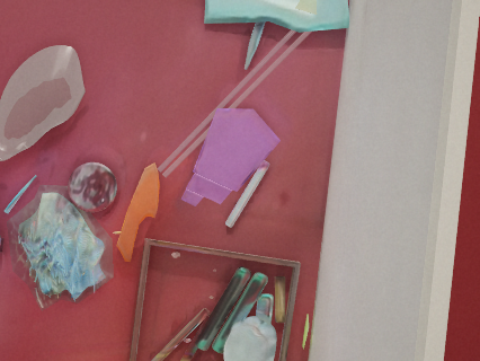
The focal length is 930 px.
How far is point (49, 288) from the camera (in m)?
1.283
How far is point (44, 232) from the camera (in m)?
1.283
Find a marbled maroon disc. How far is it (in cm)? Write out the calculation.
Pixel: (97, 178)
Opposite edges: (67, 187), (116, 187)
Span in the image = 116 - 67 = 49 px
True span ≈ 6.9 cm
Depth = focal length · true span / span in the image = 930 · 6.9 / 49 = 131.0 cm
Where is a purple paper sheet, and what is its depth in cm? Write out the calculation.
Pixel: (223, 156)
Opposite edges: (217, 202), (254, 109)
Span in the image = √((254 - 217)² + (202 - 109)²) = 100 px
True span ≈ 14.1 cm
Depth = focal length · true span / span in the image = 930 · 14.1 / 100 = 131.1 cm
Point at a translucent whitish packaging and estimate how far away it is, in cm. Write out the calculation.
Pixel: (42, 82)
Opposite edges: (12, 74), (51, 127)
Span in the image = √((51 - 12)² + (127 - 74)²) = 66 px
True span ≈ 9.5 cm
Depth = focal length · true span / span in the image = 930 · 9.5 / 66 = 133.9 cm
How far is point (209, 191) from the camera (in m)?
1.300
